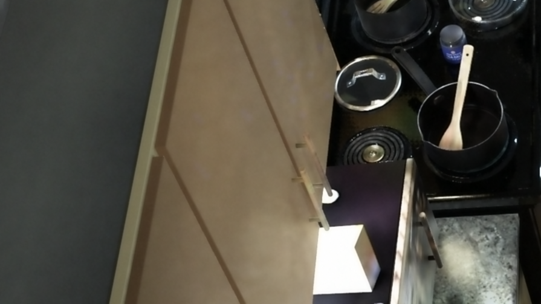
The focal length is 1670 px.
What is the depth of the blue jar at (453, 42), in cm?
430.7
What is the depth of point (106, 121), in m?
2.517
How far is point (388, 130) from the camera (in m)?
4.109
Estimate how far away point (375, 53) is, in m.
4.294
